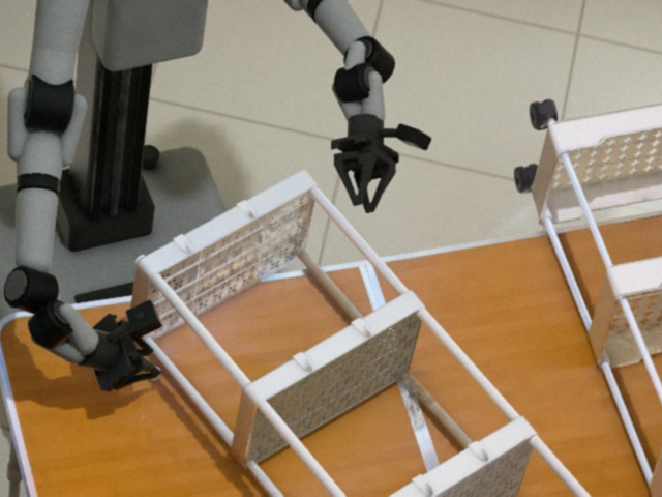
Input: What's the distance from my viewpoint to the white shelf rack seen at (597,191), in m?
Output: 4.82
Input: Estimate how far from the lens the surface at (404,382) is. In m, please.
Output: 4.55
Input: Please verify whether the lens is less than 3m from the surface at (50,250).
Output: No
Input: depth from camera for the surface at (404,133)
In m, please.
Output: 4.55
